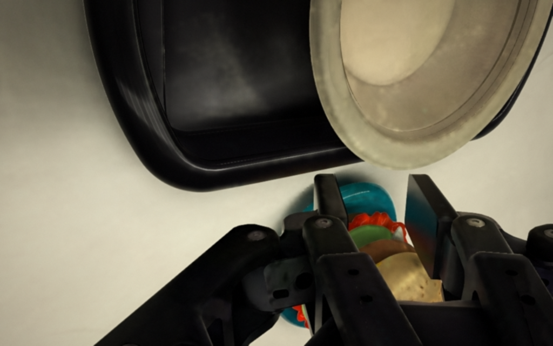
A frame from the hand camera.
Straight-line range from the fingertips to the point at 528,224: 0.326 m.
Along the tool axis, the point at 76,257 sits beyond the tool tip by 0.010 m.
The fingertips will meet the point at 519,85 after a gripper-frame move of 0.107 m right, 0.019 m up and 0.117 m forward.
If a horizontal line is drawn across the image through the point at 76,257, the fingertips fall above it.
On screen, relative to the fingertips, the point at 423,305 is lower.
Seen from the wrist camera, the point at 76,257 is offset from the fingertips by 0.121 m left.
